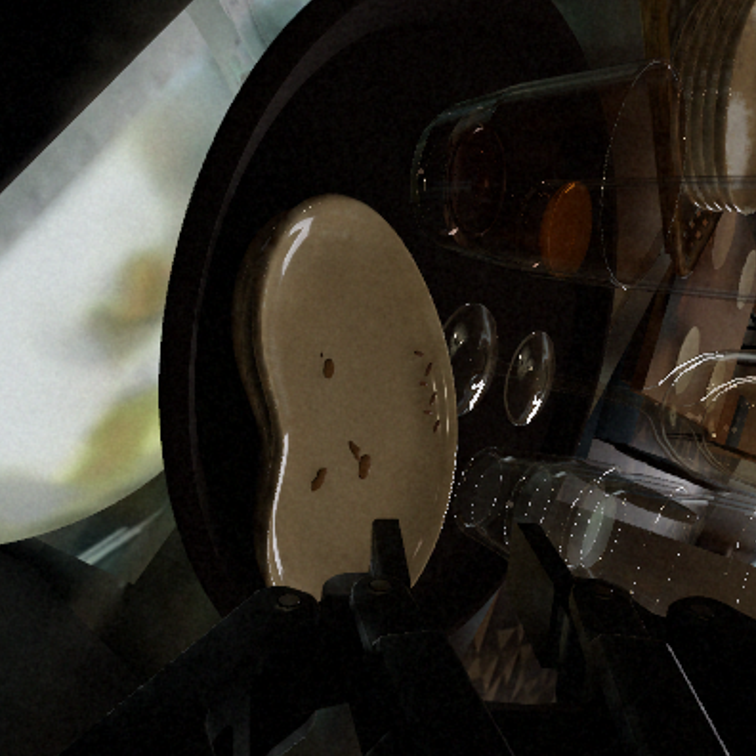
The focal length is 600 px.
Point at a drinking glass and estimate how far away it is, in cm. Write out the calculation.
Location: (476, 167)
Opposite edges: (410, 172), (682, 172)
Apparent span = 682 - 410 = 272 px
Actual span ≈ 11.9 cm
Distance = focal length × actual span / apparent span = 600 × 11.9 / 272 = 26.2 cm
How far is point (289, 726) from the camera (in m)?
0.114
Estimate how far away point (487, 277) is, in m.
0.341
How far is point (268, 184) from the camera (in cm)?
22.0
